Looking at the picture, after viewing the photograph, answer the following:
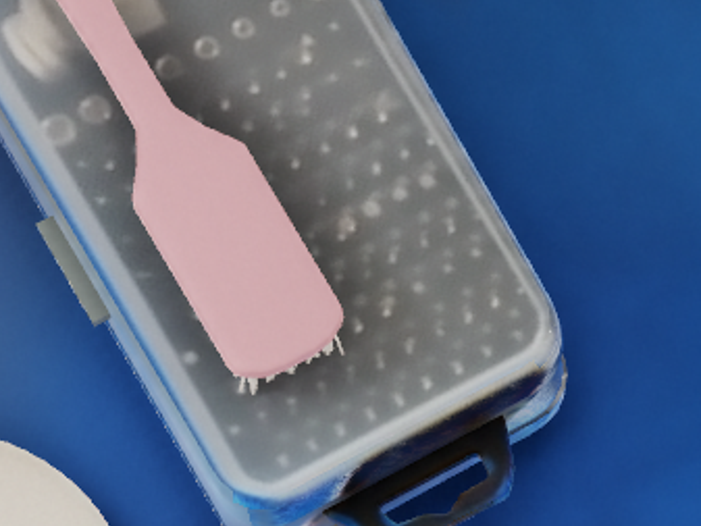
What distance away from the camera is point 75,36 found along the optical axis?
146.2 cm

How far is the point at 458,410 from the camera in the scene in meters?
1.43

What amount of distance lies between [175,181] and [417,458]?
86 millimetres

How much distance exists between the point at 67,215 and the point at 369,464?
93 millimetres

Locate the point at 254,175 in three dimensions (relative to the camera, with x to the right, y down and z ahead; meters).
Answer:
(-0.022, -0.020, 1.428)

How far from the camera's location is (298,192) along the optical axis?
1446 millimetres

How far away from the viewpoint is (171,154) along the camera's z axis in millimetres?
1431

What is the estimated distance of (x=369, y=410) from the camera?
4.677 ft

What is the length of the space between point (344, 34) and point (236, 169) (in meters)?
0.05

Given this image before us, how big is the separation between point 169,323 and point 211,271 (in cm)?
2.2

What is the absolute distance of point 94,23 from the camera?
4.735 feet

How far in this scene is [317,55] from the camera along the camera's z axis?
4.786ft

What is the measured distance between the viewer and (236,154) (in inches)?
56.31

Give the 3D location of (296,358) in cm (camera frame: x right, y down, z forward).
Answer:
(-1.2, 2.2, 141.2)
